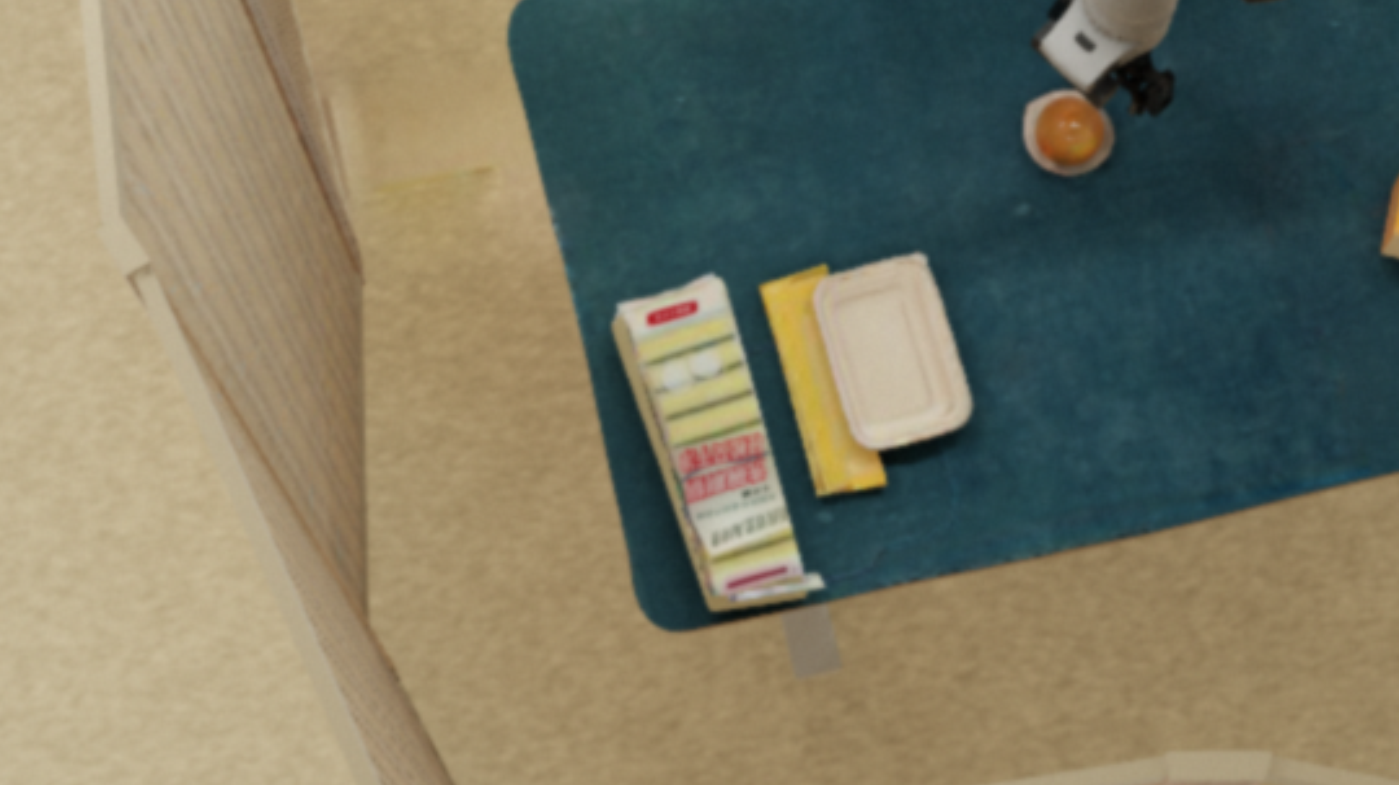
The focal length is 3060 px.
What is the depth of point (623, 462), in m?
3.10
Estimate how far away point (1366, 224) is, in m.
3.16
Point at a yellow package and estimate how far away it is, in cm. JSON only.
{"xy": [830, 431], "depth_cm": 309.5}
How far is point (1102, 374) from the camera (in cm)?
312.8
